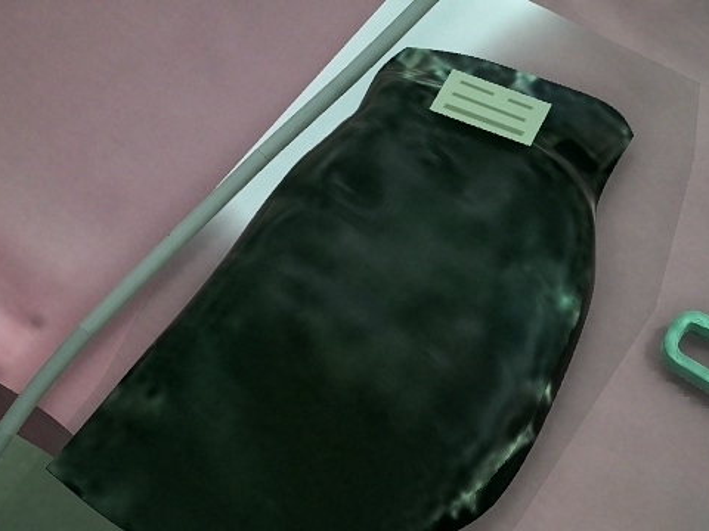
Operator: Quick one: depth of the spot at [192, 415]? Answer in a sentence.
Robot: I'd estimate 23.5 inches.
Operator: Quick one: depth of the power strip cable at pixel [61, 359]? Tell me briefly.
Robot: Depth: 24.0 inches.
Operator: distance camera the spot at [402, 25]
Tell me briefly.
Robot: Close to 25.9 inches.
